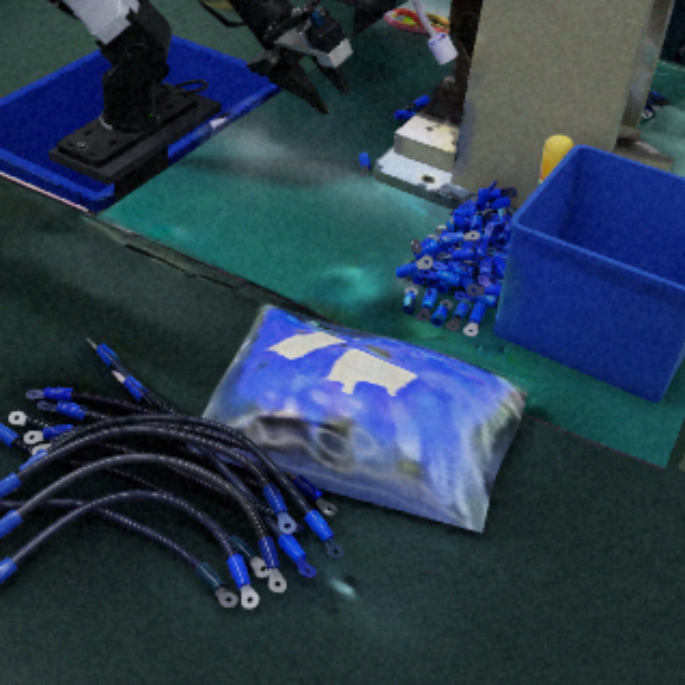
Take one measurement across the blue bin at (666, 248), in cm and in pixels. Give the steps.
Physical size ≈ 22.1 cm
Opposite edges: (567, 365), (652, 166)
Size in pixels = √((652 - 567)² + (365 - 166)²) = 216 px
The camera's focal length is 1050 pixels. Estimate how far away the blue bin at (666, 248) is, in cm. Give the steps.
Distance from the camera = focal length · physical size / size in pixels = 1050 · 22.1 / 216 = 107.4 cm
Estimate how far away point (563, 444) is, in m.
0.931
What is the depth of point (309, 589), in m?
0.801
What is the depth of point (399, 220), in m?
1.192
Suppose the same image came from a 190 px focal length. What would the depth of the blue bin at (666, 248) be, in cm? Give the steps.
Distance from the camera = focal length · physical size / size in pixels = 190 · 22.1 / 216 = 19.4 cm
